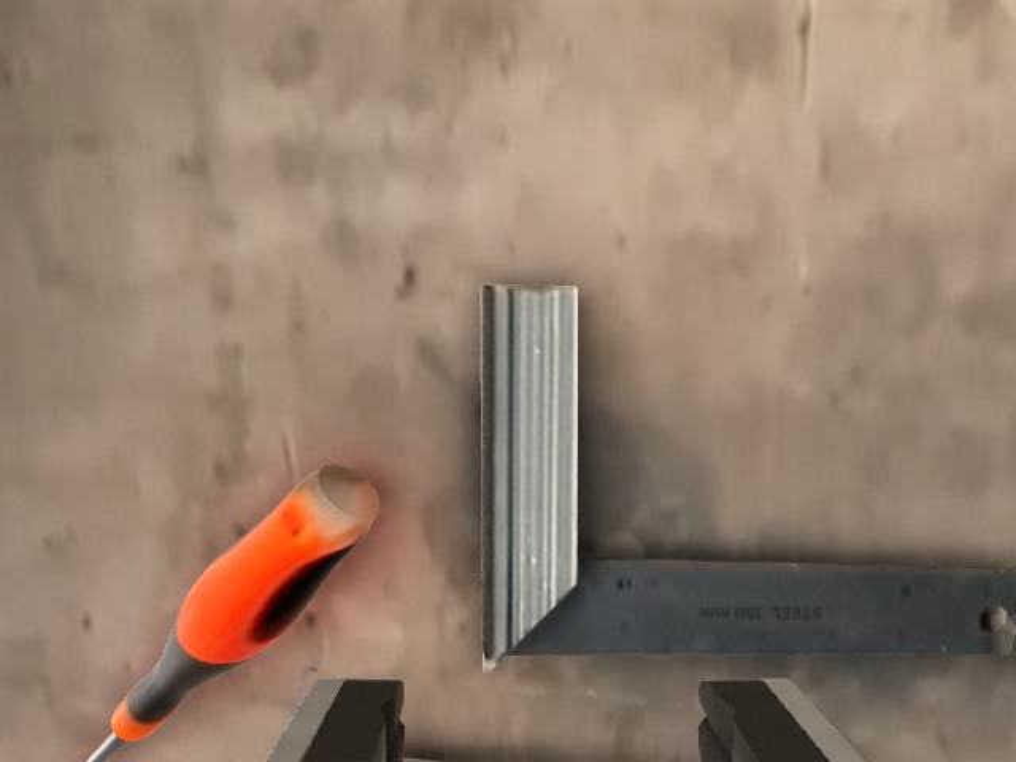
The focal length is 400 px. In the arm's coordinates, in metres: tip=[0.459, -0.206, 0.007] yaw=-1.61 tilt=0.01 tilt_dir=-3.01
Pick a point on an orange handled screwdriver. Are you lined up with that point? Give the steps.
Orange handled screwdriver: at (292, 546)
Where the gripper would land: (530, 548)
Gap right in the picture: about -0.070 m
Gap up in the picture: about 0.009 m
Picture right, in the arm's axes = (cos(yaw), sin(yaw)) = (cos(-1.61), sin(-1.61)) = (-0.039, -0.999)
Picture up, in the arm's axes = (-sin(yaw), cos(yaw)) = (0.999, -0.039)
Move = gap right * picture right + gap up * picture up = -0.070 * (-0.039, -0.999) + 0.009 * (0.999, -0.039) = (0.012, 0.070) m
Target = tip + move = (0.459, -0.206) + (0.012, 0.070) = (0.471, -0.136) m
Distance to move = sqrt(0.012^2 + 0.070^2) = 0.071 m
Lined up (within 0.02 m)? 0.071 >= 0.02, so no
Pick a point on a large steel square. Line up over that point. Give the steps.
Large steel square: at (531, 505)
Where the gripper would land: (530, 548)
Gap right in the picture: about -0.001 m
Gap up in the picture: about 0.015 m
Picture right, in the arm's axes = (cos(yaw), sin(yaw)) = (cos(-1.61), sin(-1.61)) = (-0.039, -0.999)
Picture up, in the arm's axes = (-sin(yaw), cos(yaw)) = (0.999, -0.039)
Move = gap right * picture right + gap up * picture up = -0.001 * (-0.039, -0.999) + 0.015 * (0.999, -0.039) = (0.015, 0.000) m
Target = tip + move = (0.459, -0.206) + (0.015, 0.000) = (0.474, -0.206) m
Distance to move = sqrt(0.015^2 + 0.000^2) = 0.015 m
Lined up already (within 0.02 m)? 0.015 < 0.02, so yes
